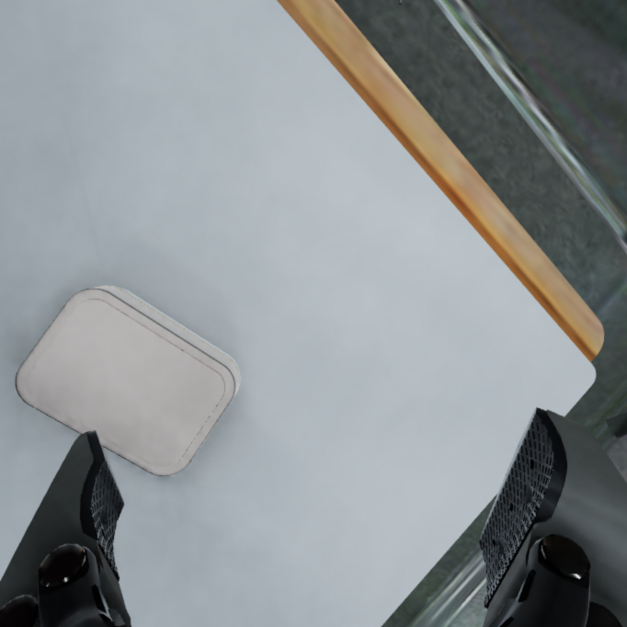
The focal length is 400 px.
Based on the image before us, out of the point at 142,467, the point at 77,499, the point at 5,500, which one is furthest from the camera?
the point at 5,500

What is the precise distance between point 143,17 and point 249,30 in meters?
0.082

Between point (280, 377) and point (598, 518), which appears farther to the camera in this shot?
point (280, 377)

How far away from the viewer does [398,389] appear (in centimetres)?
36.1

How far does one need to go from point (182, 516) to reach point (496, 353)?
1.031 feet

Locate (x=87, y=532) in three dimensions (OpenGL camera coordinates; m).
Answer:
(-0.052, -0.050, -0.091)

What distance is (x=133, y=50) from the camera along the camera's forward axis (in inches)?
12.54

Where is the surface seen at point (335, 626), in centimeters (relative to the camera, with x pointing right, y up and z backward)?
(1.9, -27.9, -35.2)

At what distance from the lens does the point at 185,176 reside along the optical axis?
326 millimetres

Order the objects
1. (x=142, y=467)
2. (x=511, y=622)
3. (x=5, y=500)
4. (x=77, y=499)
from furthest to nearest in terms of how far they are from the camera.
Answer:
(x=5, y=500) → (x=142, y=467) → (x=77, y=499) → (x=511, y=622)

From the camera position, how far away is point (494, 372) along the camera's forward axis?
0.379 meters

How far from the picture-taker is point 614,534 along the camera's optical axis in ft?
0.250

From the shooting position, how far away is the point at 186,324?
327 millimetres

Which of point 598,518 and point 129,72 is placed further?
point 129,72

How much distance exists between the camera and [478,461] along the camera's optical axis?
0.377m

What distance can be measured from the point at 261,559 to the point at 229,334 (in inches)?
7.68

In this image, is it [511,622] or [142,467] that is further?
[142,467]

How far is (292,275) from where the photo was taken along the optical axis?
1.125 ft

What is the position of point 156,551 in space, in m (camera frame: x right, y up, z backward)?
(-0.128, -0.194, -0.324)

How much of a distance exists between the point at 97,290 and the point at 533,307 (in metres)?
0.374

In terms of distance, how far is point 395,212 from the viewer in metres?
0.359

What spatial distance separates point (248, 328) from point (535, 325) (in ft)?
0.896

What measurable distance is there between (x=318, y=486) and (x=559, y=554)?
29.8 cm
